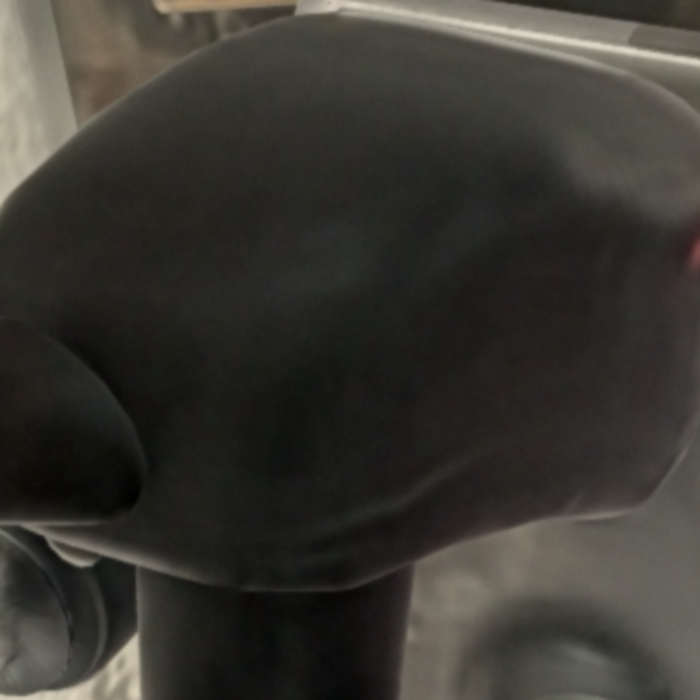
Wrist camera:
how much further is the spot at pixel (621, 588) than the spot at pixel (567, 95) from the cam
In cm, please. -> 5.4 centimeters
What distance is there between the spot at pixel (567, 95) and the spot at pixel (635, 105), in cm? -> 0.9 centimeters
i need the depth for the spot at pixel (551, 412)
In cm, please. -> 15.7 centimeters
